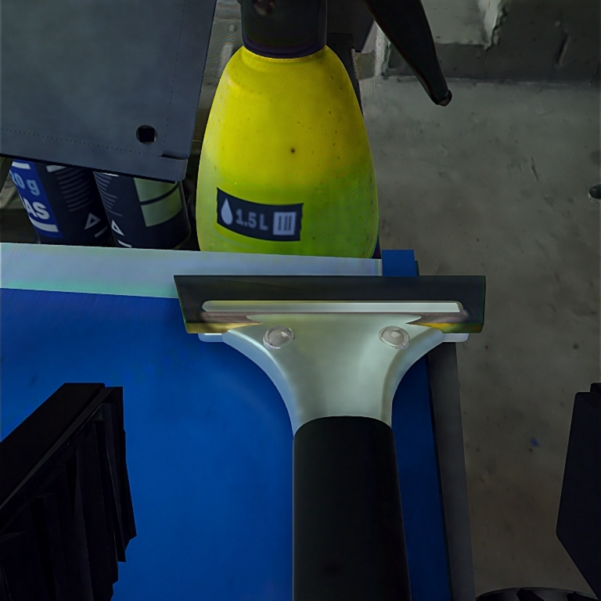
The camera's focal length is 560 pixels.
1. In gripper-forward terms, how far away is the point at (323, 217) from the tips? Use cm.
28.4
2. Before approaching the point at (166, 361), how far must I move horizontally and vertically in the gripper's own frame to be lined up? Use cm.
left by 5.5; down by 2.3
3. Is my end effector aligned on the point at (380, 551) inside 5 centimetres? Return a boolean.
True
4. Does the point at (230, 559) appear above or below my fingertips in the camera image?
Below
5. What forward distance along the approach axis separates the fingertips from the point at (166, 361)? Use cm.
10.3
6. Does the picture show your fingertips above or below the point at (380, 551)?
Above
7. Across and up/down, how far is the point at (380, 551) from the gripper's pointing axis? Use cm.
right by 0.9; down by 3.2
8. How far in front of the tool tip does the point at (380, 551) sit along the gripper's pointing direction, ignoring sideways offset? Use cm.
1.8
